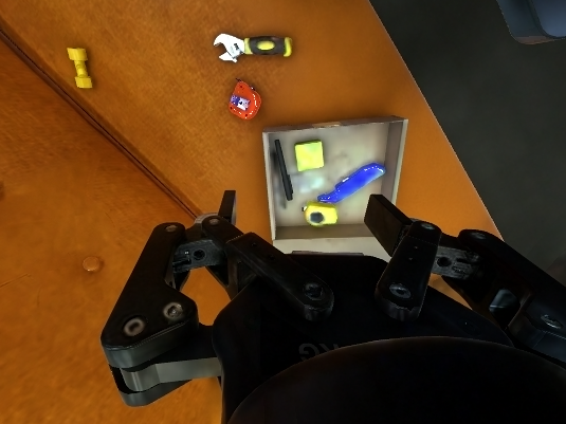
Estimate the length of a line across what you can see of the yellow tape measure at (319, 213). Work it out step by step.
Actual size ≈ 6.7 cm
Opposite edges: (304, 213), (336, 213)
Size in pixels = 336 − 304 = 32 px
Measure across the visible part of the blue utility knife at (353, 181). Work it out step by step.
Actual size ≈ 13.1 cm
Opposite edges: (323, 201), (380, 165)
Size in pixels = √((380 − 323)² + (201 − 165)²) = 67 px
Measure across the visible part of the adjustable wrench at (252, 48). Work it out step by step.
Actual size ≈ 11.7 cm
Opposite edges: (224, 47), (291, 51)
Size in pixels = √((291 − 224)² + (51 − 47)²) = 67 px
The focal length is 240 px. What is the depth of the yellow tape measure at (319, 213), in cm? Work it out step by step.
Distance from the camera = focal length × actual size / size in pixels = 240 × 6.7 / 32 = 50.2 cm
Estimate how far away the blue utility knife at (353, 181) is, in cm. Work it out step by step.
Distance from the camera = focal length × actual size / size in pixels = 240 × 13.1 / 67 = 46.9 cm
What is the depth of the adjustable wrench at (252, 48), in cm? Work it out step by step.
Distance from the camera = focal length × actual size / size in pixels = 240 × 11.7 / 67 = 41.9 cm
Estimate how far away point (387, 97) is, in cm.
44.3
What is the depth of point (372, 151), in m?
0.474
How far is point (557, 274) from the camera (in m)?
1.074
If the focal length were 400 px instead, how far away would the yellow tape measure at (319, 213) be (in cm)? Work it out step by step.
Distance from the camera = focal length × actual size / size in pixels = 400 × 6.7 / 32 = 83.8 cm
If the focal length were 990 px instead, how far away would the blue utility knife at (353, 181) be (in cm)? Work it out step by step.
Distance from the camera = focal length × actual size / size in pixels = 990 × 13.1 / 67 = 193.6 cm
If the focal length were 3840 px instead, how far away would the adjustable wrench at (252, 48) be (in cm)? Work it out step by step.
Distance from the camera = focal length × actual size / size in pixels = 3840 × 11.7 / 67 = 670.6 cm
